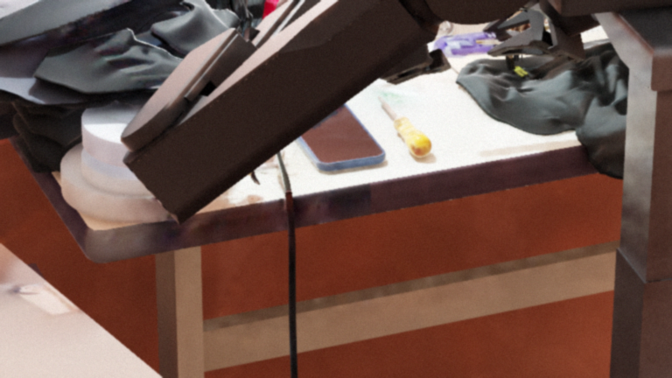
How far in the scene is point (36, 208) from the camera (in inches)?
133.10

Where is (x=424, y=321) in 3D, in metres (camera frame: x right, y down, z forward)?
(0.116, 0.173, 3.398)

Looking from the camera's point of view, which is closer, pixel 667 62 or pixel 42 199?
pixel 667 62

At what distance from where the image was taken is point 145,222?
2798 millimetres

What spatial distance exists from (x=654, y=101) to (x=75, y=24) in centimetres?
78.0

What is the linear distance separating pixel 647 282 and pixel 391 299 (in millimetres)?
904

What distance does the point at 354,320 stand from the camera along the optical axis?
335.5 centimetres

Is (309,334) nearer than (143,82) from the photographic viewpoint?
No

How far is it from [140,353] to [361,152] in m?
0.721

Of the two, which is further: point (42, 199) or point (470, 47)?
point (42, 199)

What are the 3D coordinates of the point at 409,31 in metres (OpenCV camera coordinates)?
(0.069, -0.147, 2.447)

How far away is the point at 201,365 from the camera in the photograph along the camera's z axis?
321.6 cm

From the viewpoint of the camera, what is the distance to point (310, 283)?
359.1 centimetres

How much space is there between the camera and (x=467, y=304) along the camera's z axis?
341.2 centimetres

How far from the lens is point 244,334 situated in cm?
330.0

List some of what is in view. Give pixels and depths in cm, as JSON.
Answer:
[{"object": "dark strap", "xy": [291, 320], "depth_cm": 290.4}]

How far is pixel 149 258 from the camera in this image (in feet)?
11.406

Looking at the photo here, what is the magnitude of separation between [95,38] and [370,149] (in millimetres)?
333
